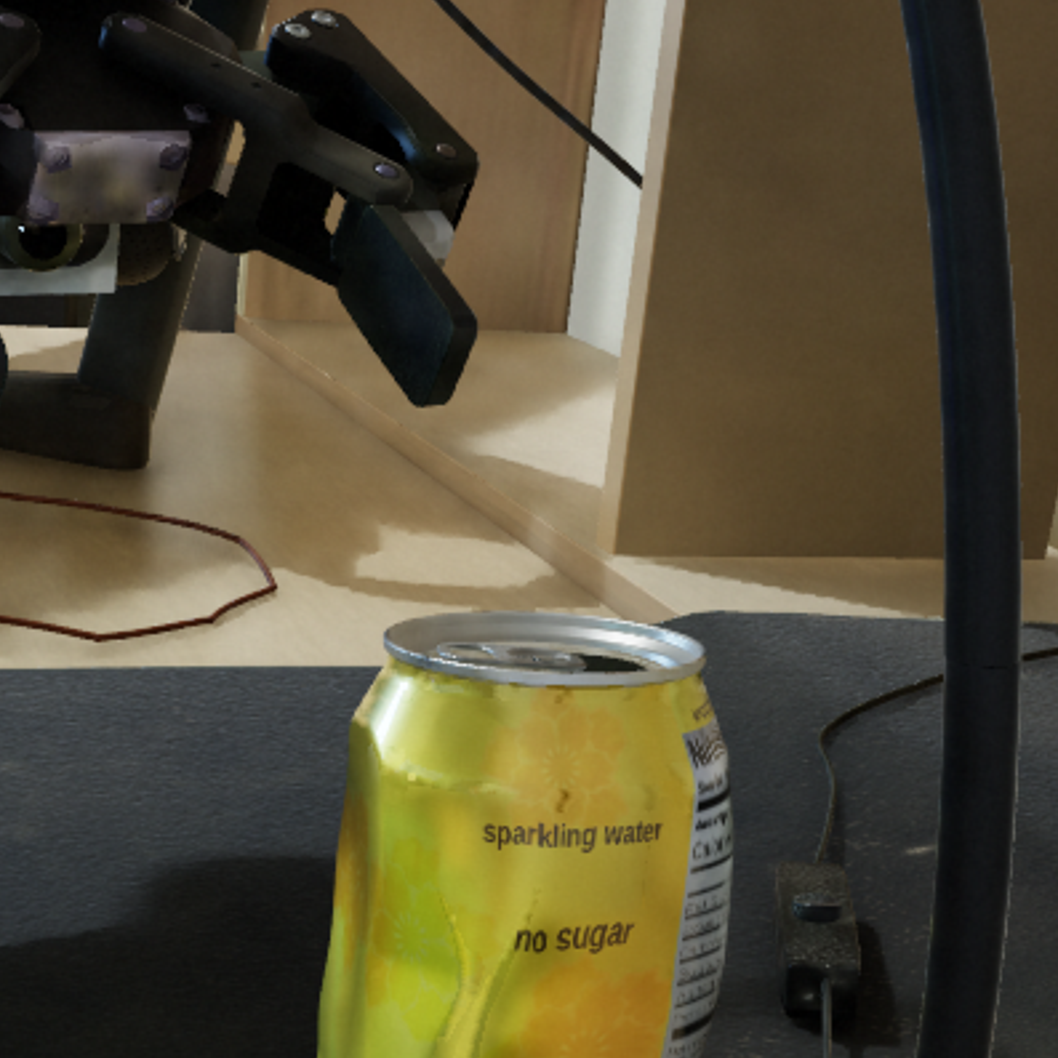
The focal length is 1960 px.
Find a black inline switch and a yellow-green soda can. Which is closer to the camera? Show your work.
Black inline switch: at (819, 918), depth ~ 47.2 cm
Yellow-green soda can: at (600, 974), depth ~ 30.9 cm
Depths: 30.9 < 47.2
Closer: yellow-green soda can
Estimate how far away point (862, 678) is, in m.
0.65
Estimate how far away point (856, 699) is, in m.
0.63
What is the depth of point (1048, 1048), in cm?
44.5
